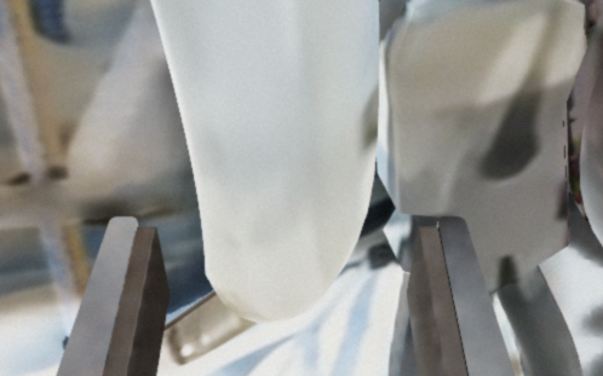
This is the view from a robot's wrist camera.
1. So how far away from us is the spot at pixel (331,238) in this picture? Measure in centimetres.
The spot at pixel (331,238) sits about 10.9cm away.
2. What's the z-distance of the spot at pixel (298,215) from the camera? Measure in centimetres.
About 10.4cm.
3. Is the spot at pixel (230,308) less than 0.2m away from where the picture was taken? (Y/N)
Y
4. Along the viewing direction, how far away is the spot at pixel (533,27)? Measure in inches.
The spot at pixel (533,27) sits about 4.3in away.
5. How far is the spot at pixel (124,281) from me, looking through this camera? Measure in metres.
About 0.101m.
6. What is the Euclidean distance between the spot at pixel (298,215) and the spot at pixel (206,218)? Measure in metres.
Approximately 0.019m.
